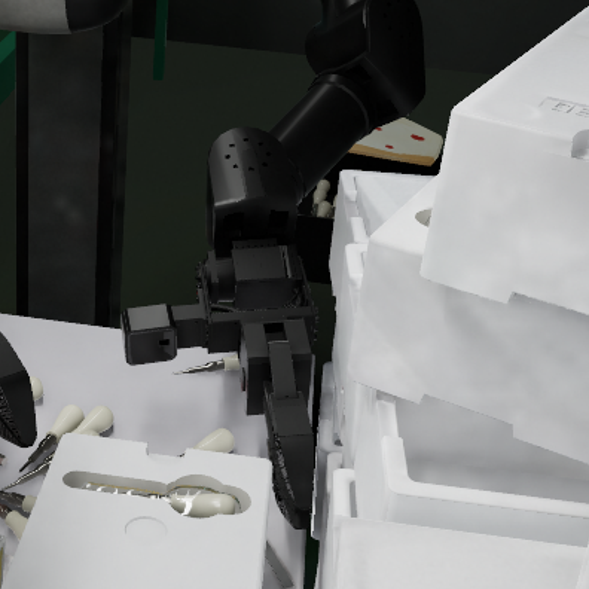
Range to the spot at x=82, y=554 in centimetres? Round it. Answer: 76
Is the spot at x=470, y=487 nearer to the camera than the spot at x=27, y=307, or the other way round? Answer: spot at x=470, y=487
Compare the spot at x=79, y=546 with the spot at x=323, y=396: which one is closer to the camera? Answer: spot at x=79, y=546
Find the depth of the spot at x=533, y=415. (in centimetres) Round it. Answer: 71
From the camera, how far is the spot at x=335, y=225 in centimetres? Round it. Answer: 112
